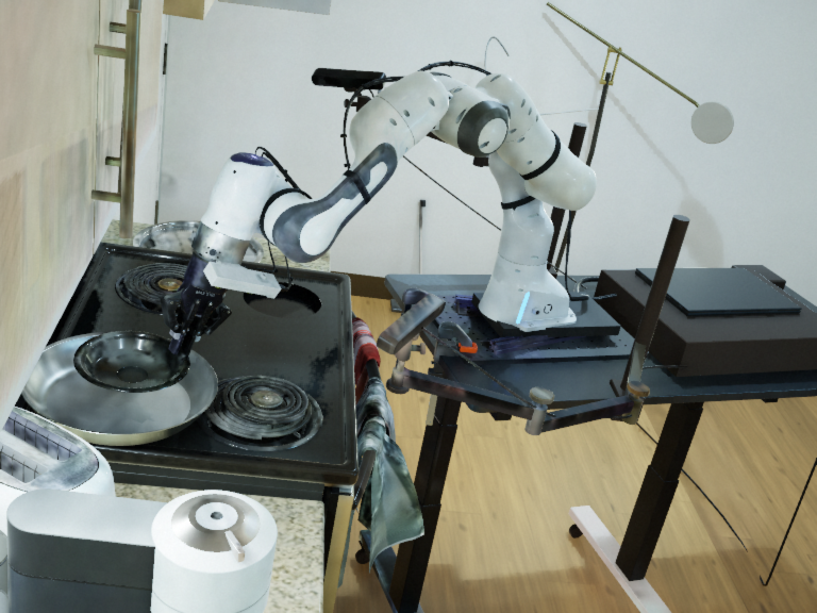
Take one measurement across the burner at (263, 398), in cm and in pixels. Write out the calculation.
Real span ≈ 15.2 cm
Opposite edges: (225, 386), (304, 412)
Span in pixels = √((304 − 225)² + (412 − 386)²) = 83 px
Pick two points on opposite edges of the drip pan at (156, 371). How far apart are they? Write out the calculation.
Real span ≈ 18.6 cm
Opposite edges: (73, 361), (190, 361)
Span in pixels = 190 − 73 = 117 px
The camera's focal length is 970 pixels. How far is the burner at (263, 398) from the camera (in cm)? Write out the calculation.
Depth = focal length × real span / span in pixels = 970 × 15.2 / 83 = 177.6 cm
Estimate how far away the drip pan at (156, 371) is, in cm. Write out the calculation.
Depth = focal length × real span / span in pixels = 970 × 18.6 / 117 = 154.2 cm
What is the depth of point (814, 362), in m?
2.306
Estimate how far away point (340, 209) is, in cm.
159.8
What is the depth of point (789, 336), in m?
2.250
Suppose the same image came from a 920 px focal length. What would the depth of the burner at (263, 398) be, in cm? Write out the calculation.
Depth = focal length × real span / span in pixels = 920 × 15.2 / 83 = 168.5 cm
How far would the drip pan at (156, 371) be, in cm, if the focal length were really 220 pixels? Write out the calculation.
Depth = focal length × real span / span in pixels = 220 × 18.6 / 117 = 35.0 cm
